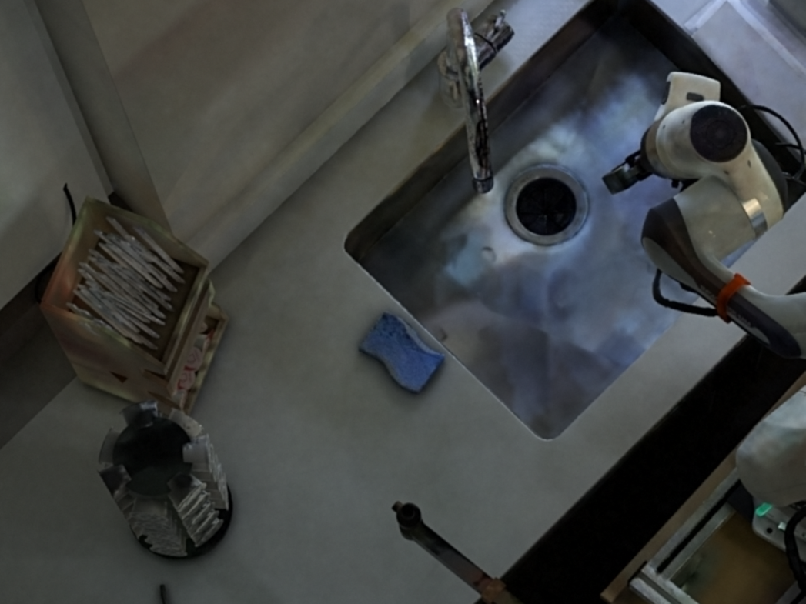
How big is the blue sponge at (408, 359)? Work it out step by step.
Physical size ≈ 10.8 cm
Edge pixels: (372, 327), (430, 378)
Size in pixels = √((430 − 372)² + (378 − 327)²) = 77 px
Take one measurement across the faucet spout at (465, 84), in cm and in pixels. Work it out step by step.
Physical size ≈ 24.7 cm
Edge pixels: (452, 8), (485, 193)
Size in pixels = √((485 − 452)² + (193 − 8)²) = 188 px
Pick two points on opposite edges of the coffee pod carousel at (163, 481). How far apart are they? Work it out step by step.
Physical size ≈ 14.2 cm
Edge pixels: (119, 507), (213, 453)
Size in pixels = √((213 − 119)² + (507 − 453)²) = 108 px
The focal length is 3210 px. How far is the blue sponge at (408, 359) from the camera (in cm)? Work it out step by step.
Depth = focal length × physical size / size in pixels = 3210 × 10.8 / 77 = 450.2 cm
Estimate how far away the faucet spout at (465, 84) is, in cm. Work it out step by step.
Depth = focal length × physical size / size in pixels = 3210 × 24.7 / 188 = 421.7 cm
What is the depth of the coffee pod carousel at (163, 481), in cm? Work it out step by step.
Depth = focal length × physical size / size in pixels = 3210 × 14.2 / 108 = 422.1 cm
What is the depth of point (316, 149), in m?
4.451
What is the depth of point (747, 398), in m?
5.141
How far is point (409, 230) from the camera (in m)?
4.664
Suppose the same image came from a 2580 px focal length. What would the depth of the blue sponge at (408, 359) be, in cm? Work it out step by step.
Depth = focal length × physical size / size in pixels = 2580 × 10.8 / 77 = 361.9 cm
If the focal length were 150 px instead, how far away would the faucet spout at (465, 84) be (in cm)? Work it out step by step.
Depth = focal length × physical size / size in pixels = 150 × 24.7 / 188 = 19.7 cm
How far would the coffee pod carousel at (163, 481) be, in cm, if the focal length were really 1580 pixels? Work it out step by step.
Depth = focal length × physical size / size in pixels = 1580 × 14.2 / 108 = 207.7 cm
